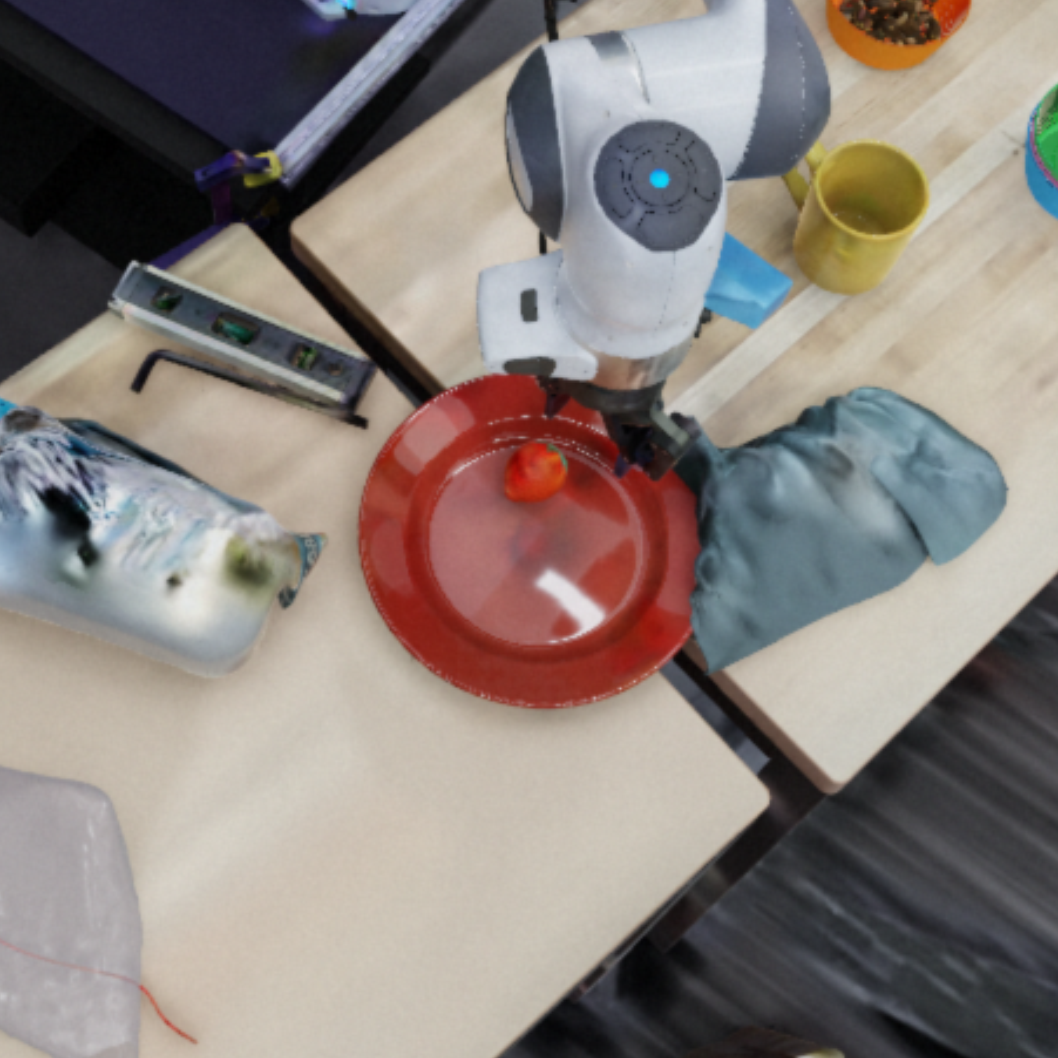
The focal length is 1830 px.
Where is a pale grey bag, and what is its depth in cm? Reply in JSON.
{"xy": [5, 848], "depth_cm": 116.6}
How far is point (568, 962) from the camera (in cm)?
121.1
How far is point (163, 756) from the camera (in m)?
1.253
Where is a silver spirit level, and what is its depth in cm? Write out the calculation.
Location: (156, 289)
Endpoints: (117, 284), (367, 389)
Apparent size = √((367 − 117)² + (389 − 284)²) = 271 px
Actual size ≈ 20.7 cm
Depth = focal length × actual size ÷ apparent size = 1830 × 20.7 ÷ 271 = 139.8 cm
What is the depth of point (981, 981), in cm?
214.7
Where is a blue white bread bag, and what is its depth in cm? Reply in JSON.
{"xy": [64, 545], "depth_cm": 120.6}
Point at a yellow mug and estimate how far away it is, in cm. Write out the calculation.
Location: (836, 238)
Endpoints: (849, 141), (872, 288)
Apparent size = √((872 − 849)² + (288 − 141)²) = 149 px
Actual size ≈ 11.9 cm
Depth = focal length × actual size ÷ apparent size = 1830 × 11.9 ÷ 149 = 146.2 cm
